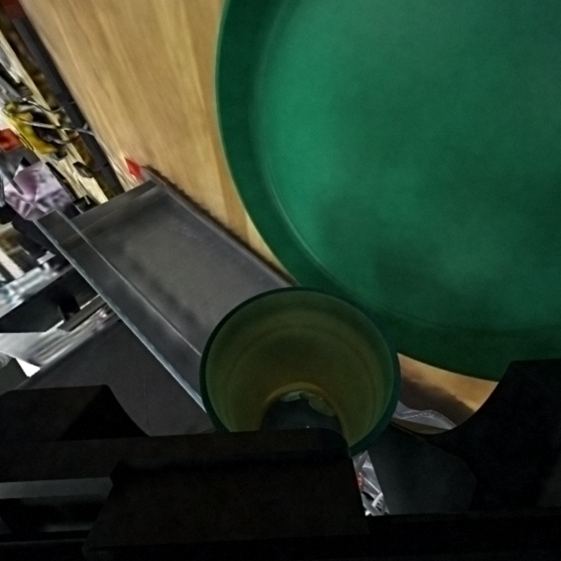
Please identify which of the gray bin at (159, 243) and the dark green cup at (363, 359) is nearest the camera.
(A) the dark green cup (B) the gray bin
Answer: A
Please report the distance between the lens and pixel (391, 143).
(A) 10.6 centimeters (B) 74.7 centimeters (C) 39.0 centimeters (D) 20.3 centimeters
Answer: A
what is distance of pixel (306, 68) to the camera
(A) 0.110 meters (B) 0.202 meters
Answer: A
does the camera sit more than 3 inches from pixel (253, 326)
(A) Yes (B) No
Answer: A
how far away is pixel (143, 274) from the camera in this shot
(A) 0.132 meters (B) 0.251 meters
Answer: B
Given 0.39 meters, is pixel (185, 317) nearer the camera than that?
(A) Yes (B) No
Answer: A
